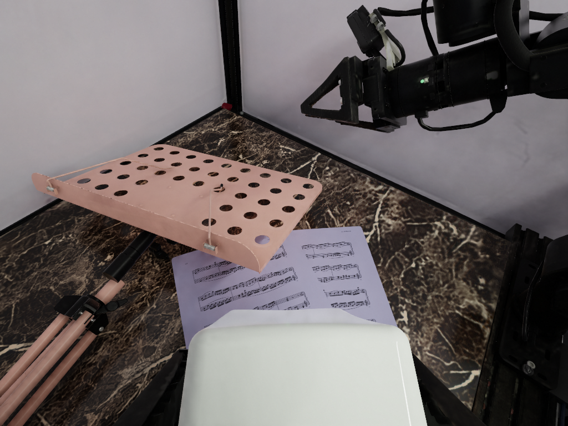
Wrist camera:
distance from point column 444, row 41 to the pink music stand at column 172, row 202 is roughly 40.4 cm
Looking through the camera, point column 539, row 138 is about 47.9 cm away.
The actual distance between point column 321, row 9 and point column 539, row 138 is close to 44.2 cm.
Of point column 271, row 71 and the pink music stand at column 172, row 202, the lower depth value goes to the pink music stand at column 172, row 202.
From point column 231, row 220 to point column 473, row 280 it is 40.4 cm.
